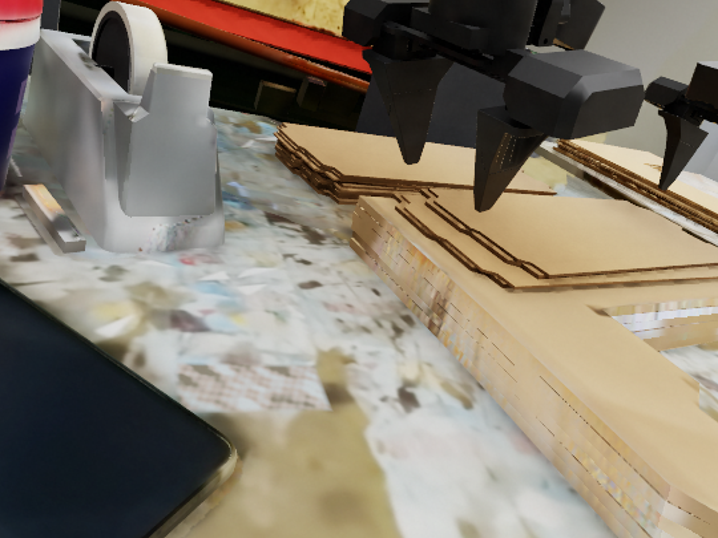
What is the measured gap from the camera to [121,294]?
0.283 meters

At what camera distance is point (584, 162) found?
957 millimetres

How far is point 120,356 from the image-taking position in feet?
0.807

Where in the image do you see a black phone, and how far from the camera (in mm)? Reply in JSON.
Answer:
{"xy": [65, 437], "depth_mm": 196}

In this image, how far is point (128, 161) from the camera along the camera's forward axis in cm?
29.9

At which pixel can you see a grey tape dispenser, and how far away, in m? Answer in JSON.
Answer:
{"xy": [129, 183], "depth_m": 0.304}

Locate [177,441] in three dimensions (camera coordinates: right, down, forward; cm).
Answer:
(-6.3, 6.0, 20.8)

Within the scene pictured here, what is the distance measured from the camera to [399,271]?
1.182ft

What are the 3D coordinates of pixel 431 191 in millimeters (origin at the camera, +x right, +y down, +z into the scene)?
(54, -57, 425)

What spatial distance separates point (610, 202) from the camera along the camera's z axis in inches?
22.24

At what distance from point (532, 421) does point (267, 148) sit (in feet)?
1.191

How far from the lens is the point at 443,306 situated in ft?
1.080

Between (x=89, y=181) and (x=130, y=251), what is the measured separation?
4.9cm

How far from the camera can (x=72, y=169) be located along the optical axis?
34.6 centimetres

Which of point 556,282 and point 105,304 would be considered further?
point 556,282

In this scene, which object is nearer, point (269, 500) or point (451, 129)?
point (269, 500)

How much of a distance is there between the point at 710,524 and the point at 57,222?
324mm

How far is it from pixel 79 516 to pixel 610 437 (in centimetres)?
19.8

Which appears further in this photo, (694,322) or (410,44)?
(694,322)
